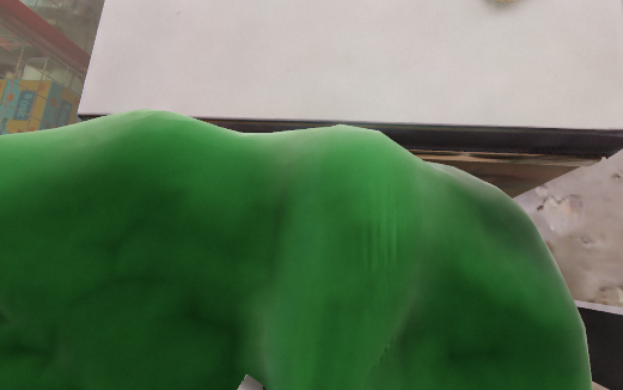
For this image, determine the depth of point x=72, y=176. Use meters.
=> About 0.090 meters from the camera.
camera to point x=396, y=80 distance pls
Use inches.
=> Depth: 18.6 inches.
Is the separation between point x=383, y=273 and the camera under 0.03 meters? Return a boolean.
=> False
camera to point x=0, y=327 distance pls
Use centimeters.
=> That's 9.2 centimeters.
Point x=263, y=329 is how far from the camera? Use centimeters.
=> I'd say 6.8 centimeters.
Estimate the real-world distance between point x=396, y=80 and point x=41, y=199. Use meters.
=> That's roughly 0.458 meters.
